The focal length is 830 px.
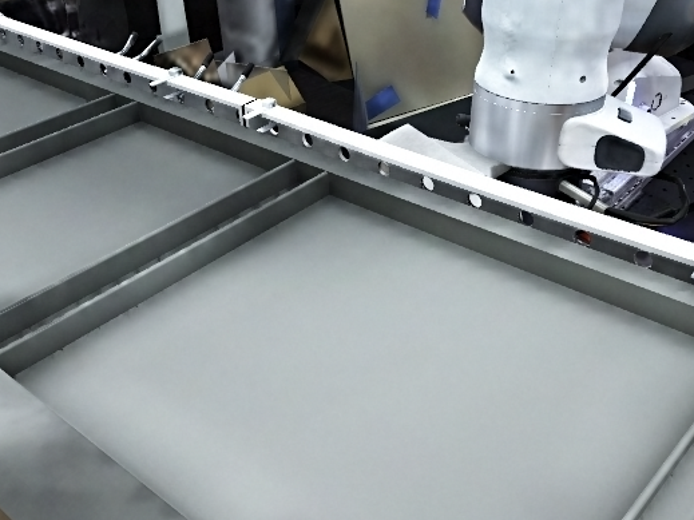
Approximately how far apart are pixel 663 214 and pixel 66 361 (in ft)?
2.831

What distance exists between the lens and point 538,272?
32.5 centimetres

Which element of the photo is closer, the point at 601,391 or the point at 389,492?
the point at 389,492

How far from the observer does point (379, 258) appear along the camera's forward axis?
342 millimetres

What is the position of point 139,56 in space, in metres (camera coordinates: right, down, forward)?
(-0.166, -0.163, 0.664)

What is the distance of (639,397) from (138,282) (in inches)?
7.27

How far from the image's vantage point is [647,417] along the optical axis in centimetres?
26.0

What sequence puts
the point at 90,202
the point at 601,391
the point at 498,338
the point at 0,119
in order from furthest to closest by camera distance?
the point at 0,119
the point at 90,202
the point at 498,338
the point at 601,391

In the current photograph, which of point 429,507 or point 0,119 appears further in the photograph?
point 0,119

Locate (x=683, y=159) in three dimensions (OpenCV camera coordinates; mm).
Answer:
(453, -135, 1120)

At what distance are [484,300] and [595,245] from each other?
0.051 metres

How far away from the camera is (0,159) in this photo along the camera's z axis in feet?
1.366

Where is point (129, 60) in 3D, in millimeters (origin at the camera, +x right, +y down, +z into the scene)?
(-130, -119, 493)

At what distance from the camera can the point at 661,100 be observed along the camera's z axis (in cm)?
107.5

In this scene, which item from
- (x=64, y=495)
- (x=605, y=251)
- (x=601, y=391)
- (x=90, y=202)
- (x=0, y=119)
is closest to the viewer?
(x=64, y=495)

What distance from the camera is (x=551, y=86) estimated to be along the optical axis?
0.521 metres

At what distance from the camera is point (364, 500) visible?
0.238 m

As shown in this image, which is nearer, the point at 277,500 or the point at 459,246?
the point at 277,500

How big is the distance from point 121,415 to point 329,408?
2.68 inches

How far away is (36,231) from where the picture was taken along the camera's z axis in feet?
1.225

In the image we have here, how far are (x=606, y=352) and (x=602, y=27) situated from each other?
0.947ft

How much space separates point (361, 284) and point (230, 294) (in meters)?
0.051

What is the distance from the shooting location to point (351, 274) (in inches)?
13.11
